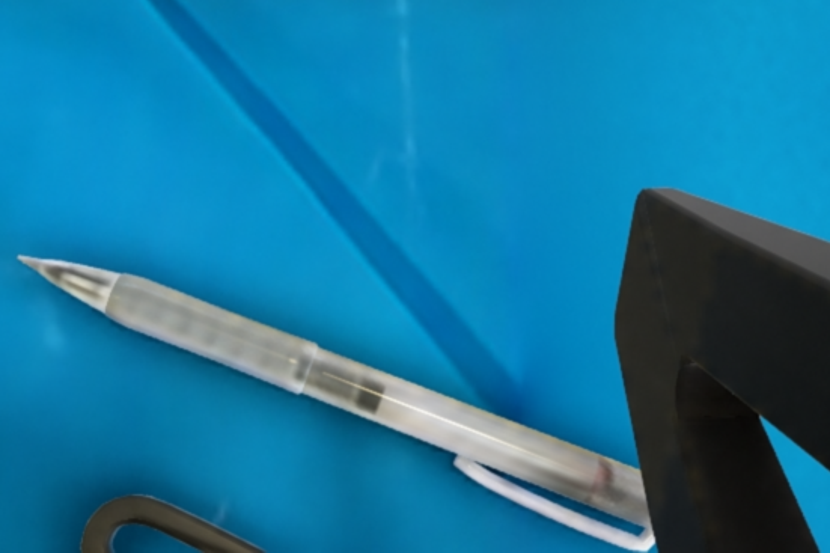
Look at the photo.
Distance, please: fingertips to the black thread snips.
About 13.0 cm
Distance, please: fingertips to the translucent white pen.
About 12.2 cm
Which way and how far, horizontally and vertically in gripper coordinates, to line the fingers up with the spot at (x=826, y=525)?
10.5 cm right / 11.3 cm down
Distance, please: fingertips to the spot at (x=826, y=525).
About 17.2 cm
